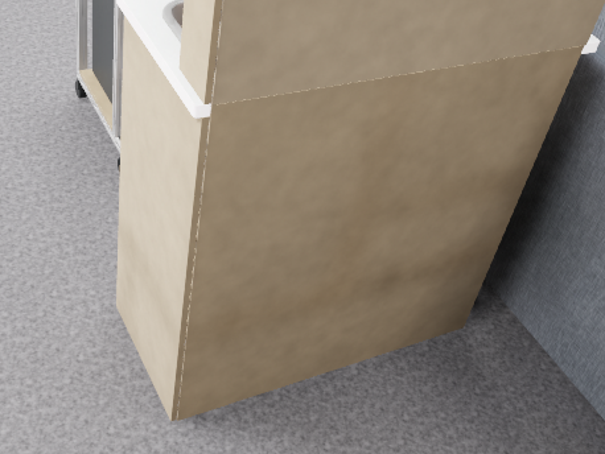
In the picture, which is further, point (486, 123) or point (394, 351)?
point (394, 351)

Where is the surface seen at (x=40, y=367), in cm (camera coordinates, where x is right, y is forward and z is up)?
(-44.7, 150.5, -24.0)

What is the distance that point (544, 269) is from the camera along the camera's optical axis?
1667 millimetres

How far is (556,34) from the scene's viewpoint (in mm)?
1261

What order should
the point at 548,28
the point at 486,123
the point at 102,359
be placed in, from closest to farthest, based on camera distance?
1. the point at 548,28
2. the point at 486,123
3. the point at 102,359

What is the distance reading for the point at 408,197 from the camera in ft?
4.444

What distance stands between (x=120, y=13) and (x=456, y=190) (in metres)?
0.739

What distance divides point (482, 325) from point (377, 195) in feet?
1.813

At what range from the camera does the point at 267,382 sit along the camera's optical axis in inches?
59.89

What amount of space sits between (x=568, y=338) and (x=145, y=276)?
795 millimetres

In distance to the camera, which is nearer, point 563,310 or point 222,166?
point 222,166

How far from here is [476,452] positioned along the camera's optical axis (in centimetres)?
152.0

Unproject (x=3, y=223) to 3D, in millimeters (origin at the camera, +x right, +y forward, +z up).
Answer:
(-589, 1742, 6)

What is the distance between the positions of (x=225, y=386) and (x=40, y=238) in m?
0.525

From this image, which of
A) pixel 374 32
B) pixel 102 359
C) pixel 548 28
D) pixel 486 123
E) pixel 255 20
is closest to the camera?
pixel 255 20

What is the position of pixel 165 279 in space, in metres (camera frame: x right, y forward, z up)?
(-0.204, 1.322, -0.078)

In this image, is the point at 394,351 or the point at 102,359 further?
the point at 394,351

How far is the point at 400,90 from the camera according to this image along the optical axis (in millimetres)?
1183

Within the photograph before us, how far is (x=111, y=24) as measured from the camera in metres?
1.811

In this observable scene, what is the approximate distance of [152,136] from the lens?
1234mm

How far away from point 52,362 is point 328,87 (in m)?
0.736

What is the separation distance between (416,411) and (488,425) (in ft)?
0.425

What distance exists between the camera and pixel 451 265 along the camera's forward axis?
1.552 m
